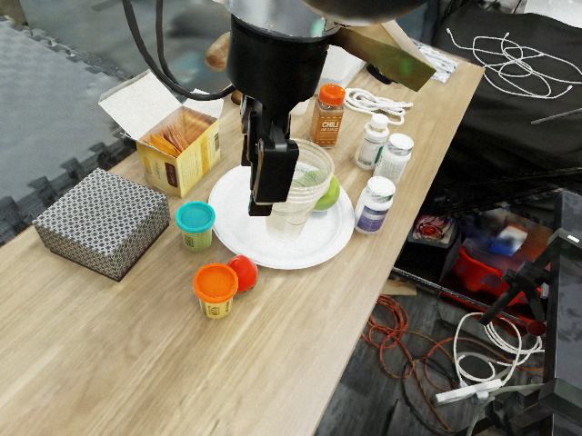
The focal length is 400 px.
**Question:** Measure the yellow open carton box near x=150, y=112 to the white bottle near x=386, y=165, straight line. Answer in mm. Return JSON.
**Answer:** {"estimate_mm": 377}

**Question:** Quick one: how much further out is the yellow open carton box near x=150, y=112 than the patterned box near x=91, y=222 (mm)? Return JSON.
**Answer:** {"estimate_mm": 108}

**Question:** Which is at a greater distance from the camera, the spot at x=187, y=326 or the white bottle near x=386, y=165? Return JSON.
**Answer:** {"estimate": "white bottle near x=386, y=165"}

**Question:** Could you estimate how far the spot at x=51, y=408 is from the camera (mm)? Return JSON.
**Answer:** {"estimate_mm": 406}

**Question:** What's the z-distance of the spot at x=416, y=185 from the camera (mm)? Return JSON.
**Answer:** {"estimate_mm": 700}

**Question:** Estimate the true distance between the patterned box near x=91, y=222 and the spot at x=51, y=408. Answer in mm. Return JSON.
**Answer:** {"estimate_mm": 204}

